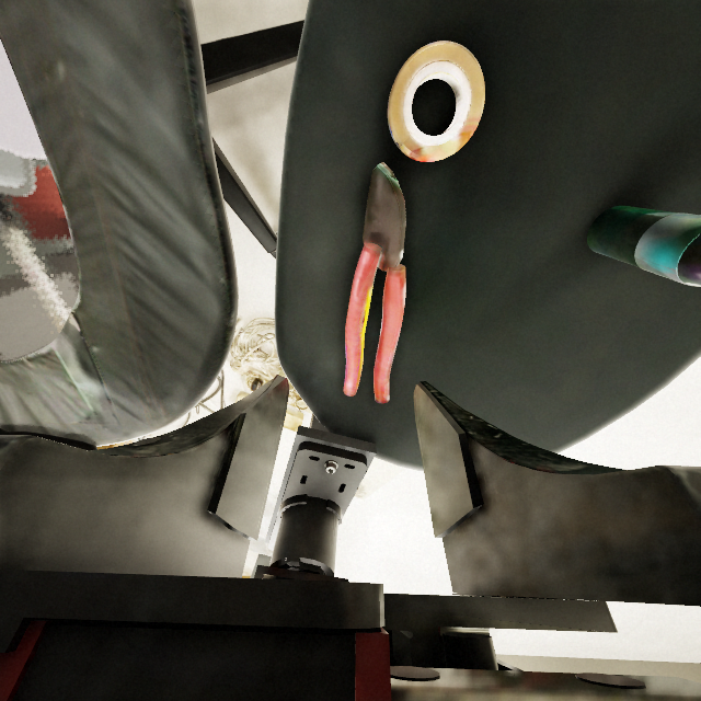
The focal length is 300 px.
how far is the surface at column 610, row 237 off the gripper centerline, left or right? 0.157 meters to the right
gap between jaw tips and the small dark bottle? 0.176 meters
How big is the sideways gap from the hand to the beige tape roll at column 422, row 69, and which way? 0.033 meters to the right
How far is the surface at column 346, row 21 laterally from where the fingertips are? 0.006 meters to the left
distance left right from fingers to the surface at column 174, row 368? 0.131 meters to the left
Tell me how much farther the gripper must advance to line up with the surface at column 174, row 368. 0.044 meters
